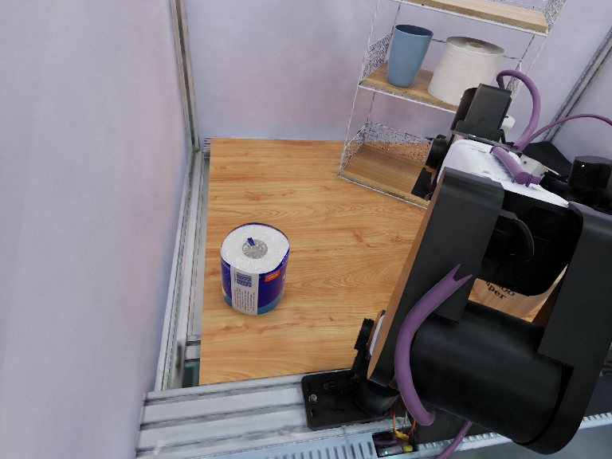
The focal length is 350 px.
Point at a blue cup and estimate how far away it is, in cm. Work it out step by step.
Position in the image: (412, 44)
Edge pixels: (389, 53), (423, 59)
Size in the image = √((423 − 389)² + (59 − 53)²) = 35 px
True size ≈ 7.0 cm
Depth = focal length × true size / size in the image = 350 × 7.0 / 35 = 70.0 cm
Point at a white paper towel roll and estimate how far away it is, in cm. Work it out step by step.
Position in the image: (449, 86)
Edge pixels: (453, 105), (477, 39)
Size in the image = √((477 − 453)² + (105 − 39)²) = 70 px
True size ≈ 14.2 cm
Depth = focal length × true size / size in the image = 350 × 14.2 / 70 = 71.0 cm
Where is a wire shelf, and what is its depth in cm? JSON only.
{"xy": [401, 170], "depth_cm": 95.7}
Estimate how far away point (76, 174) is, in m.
0.294
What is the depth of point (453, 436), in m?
0.479
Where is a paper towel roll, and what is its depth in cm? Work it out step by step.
Position in the image: (253, 245)
Edge pixels: (245, 313), (258, 223)
Size in the image = √((258 − 245)² + (313 − 223)²) = 91 px
True size ≈ 15.3 cm
Depth = focal length × true size / size in the image = 350 × 15.3 / 91 = 58.8 cm
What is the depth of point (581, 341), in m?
0.155
